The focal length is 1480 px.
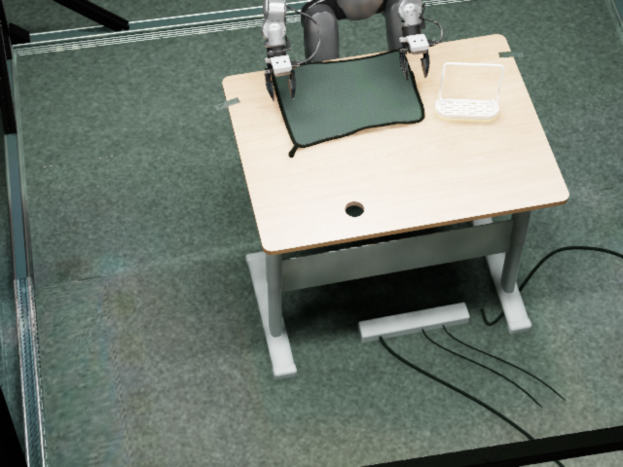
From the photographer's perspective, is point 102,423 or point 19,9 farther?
point 19,9

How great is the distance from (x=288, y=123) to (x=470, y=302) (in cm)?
84.5

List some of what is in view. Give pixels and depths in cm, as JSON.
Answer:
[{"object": "small white rack", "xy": [479, 111], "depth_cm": 392.9}]

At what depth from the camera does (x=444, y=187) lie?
3.777m

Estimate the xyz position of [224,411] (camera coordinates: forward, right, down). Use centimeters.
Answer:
(412.2, -24.2, 49.4)

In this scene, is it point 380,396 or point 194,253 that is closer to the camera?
point 380,396

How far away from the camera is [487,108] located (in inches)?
154.36

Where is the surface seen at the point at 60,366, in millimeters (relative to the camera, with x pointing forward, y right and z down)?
(4211, -712, 377)

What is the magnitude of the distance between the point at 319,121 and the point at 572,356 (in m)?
1.022

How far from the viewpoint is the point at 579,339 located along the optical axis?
425.7 cm

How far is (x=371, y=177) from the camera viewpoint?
379.5 cm

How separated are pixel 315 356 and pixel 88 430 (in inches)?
26.44

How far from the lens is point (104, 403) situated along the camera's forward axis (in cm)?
413.9

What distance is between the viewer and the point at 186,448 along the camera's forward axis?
4054mm

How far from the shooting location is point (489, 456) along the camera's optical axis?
3216 mm

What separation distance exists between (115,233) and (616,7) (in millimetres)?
1853

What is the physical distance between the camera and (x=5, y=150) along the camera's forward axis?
461.8 cm

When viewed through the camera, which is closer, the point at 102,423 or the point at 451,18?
the point at 102,423
